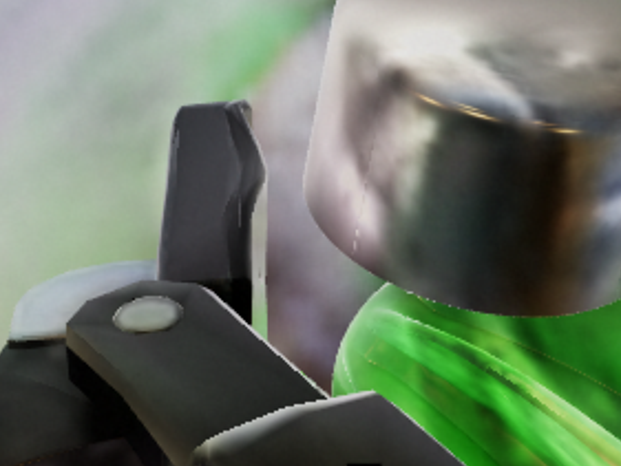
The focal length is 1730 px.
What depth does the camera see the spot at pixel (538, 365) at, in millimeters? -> 221 millimetres
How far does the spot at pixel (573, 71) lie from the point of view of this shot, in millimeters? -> 191 millimetres
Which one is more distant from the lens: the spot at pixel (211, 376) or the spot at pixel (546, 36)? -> the spot at pixel (546, 36)
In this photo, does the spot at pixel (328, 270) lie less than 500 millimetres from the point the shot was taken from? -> yep
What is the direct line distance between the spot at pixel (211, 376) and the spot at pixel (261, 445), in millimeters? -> 15 millimetres
